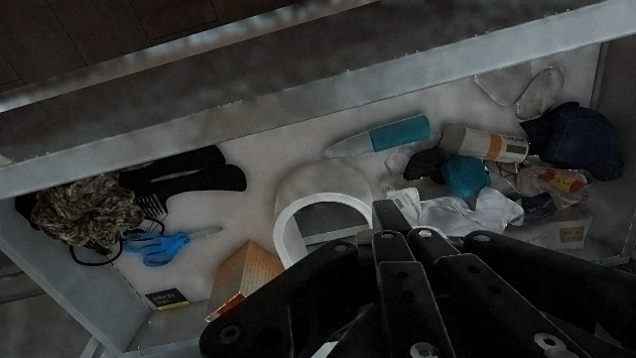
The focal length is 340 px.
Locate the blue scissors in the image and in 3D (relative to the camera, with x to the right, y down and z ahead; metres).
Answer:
(167, 242), at (-0.201, 0.085, 0.450)

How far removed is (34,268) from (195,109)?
36.6cm

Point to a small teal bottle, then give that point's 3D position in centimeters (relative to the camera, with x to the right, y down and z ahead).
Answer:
(378, 138), at (6.5, -4.3, 35.8)

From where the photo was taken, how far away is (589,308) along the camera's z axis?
91 millimetres

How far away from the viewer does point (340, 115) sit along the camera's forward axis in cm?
36.9

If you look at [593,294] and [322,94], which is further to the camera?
[322,94]

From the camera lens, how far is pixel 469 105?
368 millimetres

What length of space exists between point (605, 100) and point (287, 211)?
1.179 feet

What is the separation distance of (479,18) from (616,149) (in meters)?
0.311

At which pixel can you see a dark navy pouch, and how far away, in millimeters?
[535,135], 369 millimeters

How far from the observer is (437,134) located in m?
0.383

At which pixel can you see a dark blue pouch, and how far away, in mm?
(578, 132), 345 mm

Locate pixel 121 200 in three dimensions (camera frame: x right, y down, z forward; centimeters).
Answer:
(-21.8, 2.4, 37.3)

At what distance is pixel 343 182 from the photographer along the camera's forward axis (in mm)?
363

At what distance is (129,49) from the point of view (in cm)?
90.8

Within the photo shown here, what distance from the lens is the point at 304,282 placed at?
9.7cm

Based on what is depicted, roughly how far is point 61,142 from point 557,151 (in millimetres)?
439

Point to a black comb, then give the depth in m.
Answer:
[239, 184], 0.407 m

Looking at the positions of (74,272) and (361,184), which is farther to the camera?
(74,272)

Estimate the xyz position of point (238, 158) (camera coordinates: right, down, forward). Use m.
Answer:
(-0.094, -0.024, 0.394)

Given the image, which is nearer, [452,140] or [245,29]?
[245,29]

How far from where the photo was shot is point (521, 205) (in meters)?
0.408
